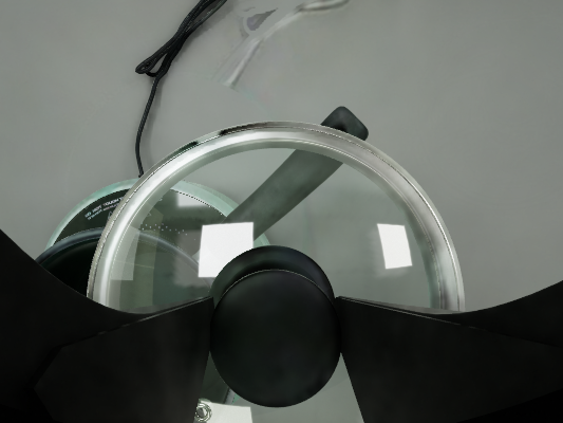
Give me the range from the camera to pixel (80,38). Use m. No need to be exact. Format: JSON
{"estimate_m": 0.37}
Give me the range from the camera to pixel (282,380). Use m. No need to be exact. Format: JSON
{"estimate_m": 0.11}
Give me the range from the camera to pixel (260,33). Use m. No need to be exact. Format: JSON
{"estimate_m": 0.37}
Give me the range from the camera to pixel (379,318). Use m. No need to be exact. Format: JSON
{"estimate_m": 0.08}
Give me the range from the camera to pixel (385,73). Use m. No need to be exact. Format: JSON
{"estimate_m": 0.37}
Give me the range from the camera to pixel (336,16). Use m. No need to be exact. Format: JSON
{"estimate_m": 0.37}
